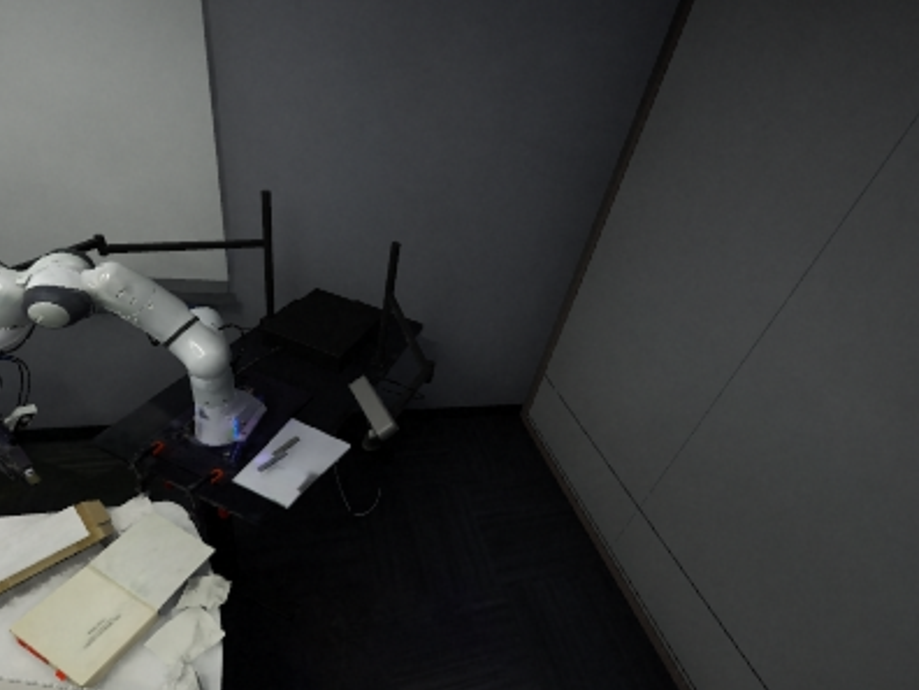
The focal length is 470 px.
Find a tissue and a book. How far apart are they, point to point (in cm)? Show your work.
Tissue: at (170, 637), depth ≈ 114.2 cm
Book: at (142, 563), depth ≈ 122.5 cm
Offset in the image plane ≈ 18.9 cm
Depth offset = 122.5 − 114.2 = 8.3 cm
Total distance = √(offset in the image plane² + depth offset²) = √(18.9² + 8.3²) = 20.6 cm
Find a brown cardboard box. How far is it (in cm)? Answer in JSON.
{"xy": [89, 514], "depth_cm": 128.8}
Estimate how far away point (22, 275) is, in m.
1.018
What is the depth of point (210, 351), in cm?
117.0
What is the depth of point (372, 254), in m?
2.165
